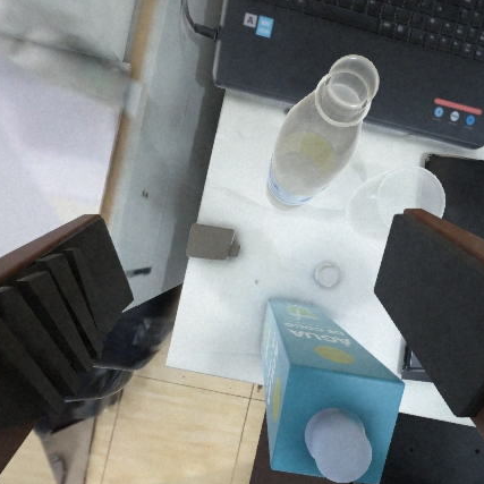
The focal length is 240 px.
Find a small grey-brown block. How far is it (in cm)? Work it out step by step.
Location: (203, 243)
Opposite edges: (188, 239), (241, 247)
Apparent span = √((241 − 188)² + (247 − 239)²) = 54 px
True span ≈ 7.3 cm
Depth = focal length × true span / apparent span = 240 × 7.3 / 54 = 32.4 cm
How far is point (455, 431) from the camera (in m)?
0.71
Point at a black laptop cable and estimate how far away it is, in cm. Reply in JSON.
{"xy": [210, 34], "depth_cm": 31.6}
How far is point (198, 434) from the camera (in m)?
1.06
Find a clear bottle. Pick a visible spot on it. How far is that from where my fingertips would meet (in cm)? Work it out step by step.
Where the fingertips would meet: at (253, 257), depth ≈ 6.8 cm
Clear bottle: at (329, 110), depth ≈ 13.1 cm
Forward = object depth − fingertip depth = 13.1 − 6.8 = 6.3 cm
Right of the fingertips ≈ 4.0 cm
Down from the fingertips ≈ -7.8 cm
Total distance = √(forward² + right² + down²) = √(6.3² + 4.0² + (-7.8)²) = 10.8 cm
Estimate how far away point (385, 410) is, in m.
0.15
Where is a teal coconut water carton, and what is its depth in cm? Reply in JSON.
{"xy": [294, 391], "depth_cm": 15.0}
